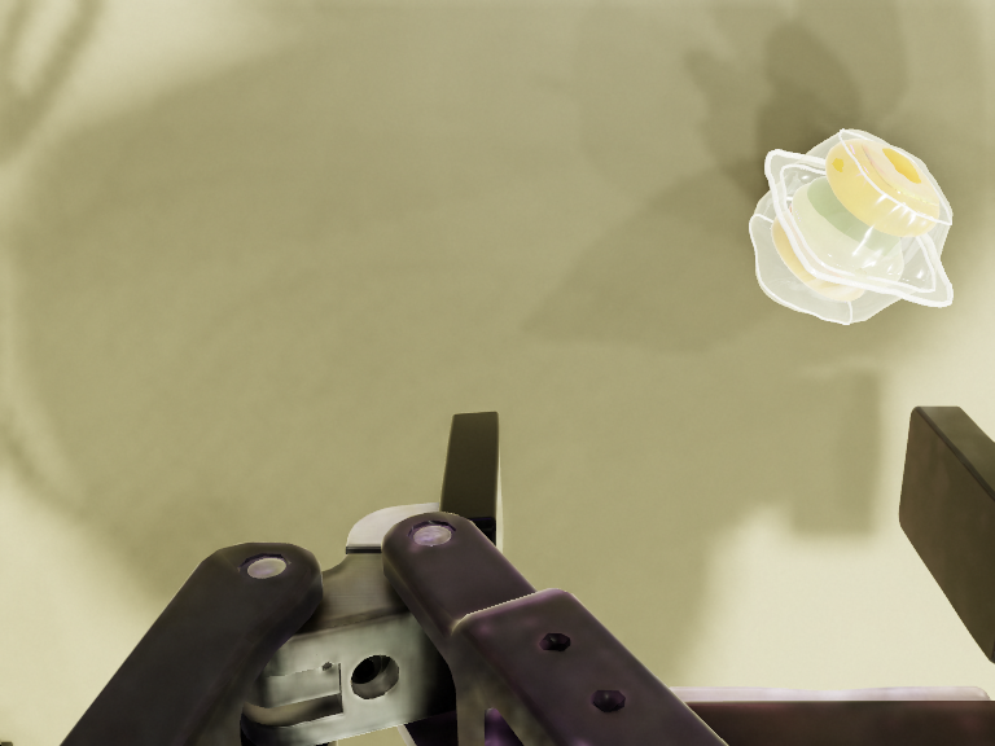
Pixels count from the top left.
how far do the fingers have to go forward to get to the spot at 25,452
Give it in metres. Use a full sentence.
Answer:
In the pointing direction, the distance still to close between the jaws and the spot at 25,452 is 0.077 m.
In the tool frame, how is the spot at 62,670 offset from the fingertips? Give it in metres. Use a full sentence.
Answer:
Shift 0.152 m to the left, 0.103 m down and 0.075 m forward.
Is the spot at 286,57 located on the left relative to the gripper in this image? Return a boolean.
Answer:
true
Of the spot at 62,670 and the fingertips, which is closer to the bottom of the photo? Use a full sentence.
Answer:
The spot at 62,670 is closer to the bottom edge than the fingertips.
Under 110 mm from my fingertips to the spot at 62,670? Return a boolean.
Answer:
false
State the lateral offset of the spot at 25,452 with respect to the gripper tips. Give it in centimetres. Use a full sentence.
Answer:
With respect to the gripper tips, the lateral displacement of the spot at 25,452 is 15.2 cm to the left.
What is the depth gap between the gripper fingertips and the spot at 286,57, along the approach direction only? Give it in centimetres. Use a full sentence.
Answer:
Ignoring sideways offset, the spot at 286,57 is ahead of the fingertips along the gripper's axis by 7.8 cm.
